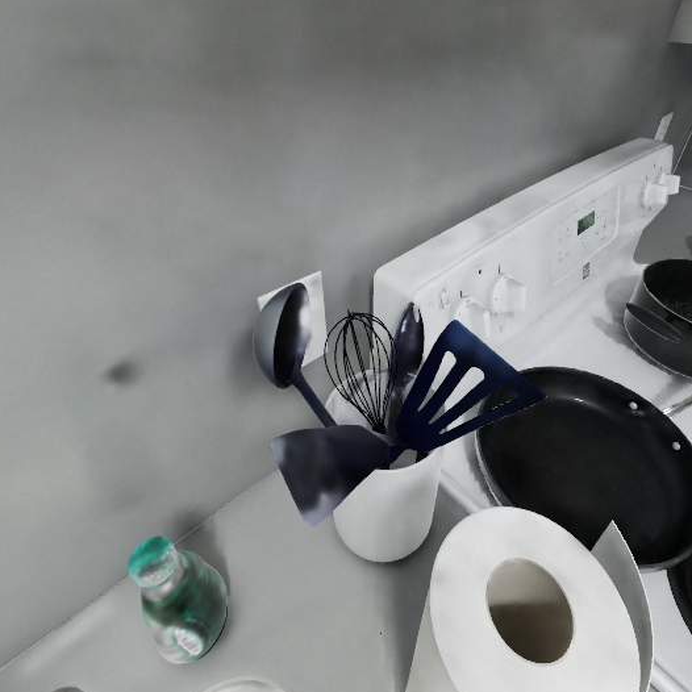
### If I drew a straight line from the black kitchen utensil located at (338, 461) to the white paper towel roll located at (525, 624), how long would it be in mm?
139 millimeters

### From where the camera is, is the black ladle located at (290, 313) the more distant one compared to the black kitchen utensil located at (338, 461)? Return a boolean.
true

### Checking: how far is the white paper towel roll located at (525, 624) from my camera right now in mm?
252 millimeters

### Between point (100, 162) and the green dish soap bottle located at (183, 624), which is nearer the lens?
point (100, 162)

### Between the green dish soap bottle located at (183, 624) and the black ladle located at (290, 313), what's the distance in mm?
267 millimeters

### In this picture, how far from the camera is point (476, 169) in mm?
498 millimeters

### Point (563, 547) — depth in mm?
219 millimeters

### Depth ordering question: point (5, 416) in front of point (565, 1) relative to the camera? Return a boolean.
true

